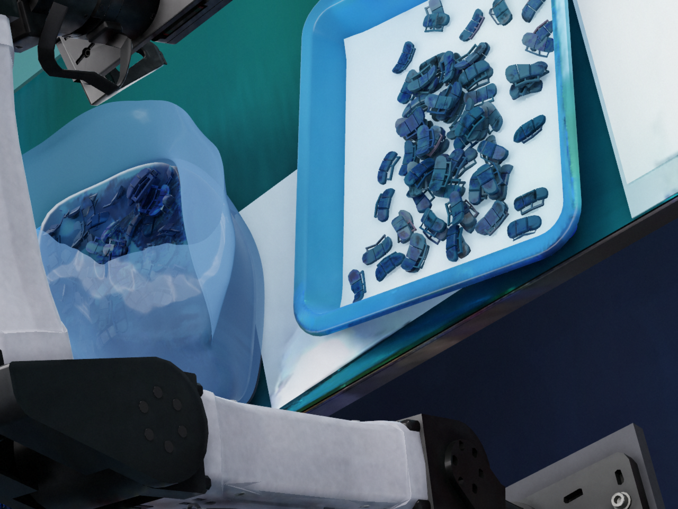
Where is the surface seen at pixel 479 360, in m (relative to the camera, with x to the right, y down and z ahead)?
(0.185, 0.139, 2.160)

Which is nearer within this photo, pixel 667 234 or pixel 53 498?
pixel 53 498

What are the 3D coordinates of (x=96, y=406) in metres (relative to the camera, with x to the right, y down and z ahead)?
(-0.113, 0.071, 0.765)

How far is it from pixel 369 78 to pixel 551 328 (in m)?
0.799

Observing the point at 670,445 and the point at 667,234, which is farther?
the point at 667,234

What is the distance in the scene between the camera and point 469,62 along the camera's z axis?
1.294 meters

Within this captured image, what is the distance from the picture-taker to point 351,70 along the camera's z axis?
1.397 m

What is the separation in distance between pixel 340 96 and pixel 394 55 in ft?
0.189

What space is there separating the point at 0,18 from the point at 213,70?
743 millimetres

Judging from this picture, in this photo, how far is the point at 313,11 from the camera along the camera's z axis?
141.2 cm

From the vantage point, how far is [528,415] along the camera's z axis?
6.792 feet

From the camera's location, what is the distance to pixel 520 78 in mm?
1240

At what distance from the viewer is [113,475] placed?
0.786m

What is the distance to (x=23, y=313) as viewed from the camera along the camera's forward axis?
0.766 metres

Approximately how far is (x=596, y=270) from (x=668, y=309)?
13.0 centimetres

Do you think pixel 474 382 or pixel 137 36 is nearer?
pixel 137 36

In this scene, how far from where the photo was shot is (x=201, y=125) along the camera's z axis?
1.525 meters

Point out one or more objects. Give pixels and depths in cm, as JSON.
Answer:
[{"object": "flat rectangular sheet", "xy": [667, 186], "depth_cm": 113.8}, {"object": "blue tray", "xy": [322, 163], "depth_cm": 134.5}]
